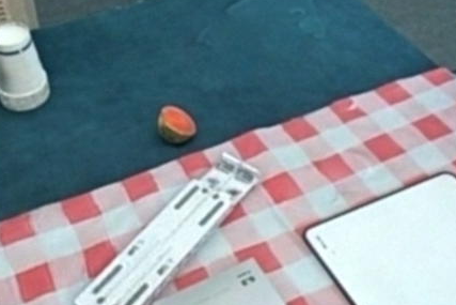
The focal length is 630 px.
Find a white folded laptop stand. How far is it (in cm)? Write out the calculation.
Position in the image: (169, 232)
Edge pixels: (150, 223), (187, 259)
Apparent span = √((187 − 150)² + (259 − 223)²) = 52 px
Physical span ≈ 6.3 cm
Depth = focal length × physical span ÷ apparent span = 630 × 6.3 ÷ 52 = 76.3 cm
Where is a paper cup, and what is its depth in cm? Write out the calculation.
Position in the image: (18, 64)
Edge pixels: (14, 22), (22, 97)
Apparent span = √((22 − 14)² + (97 − 22)²) = 75 px
Physical span ≈ 10.7 cm
Depth = focal length × physical span ÷ apparent span = 630 × 10.7 ÷ 75 = 89.9 cm
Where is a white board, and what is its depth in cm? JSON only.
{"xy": [441, 291], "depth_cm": 68.2}
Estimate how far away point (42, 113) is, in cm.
92.0
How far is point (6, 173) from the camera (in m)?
0.837
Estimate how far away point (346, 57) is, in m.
0.989
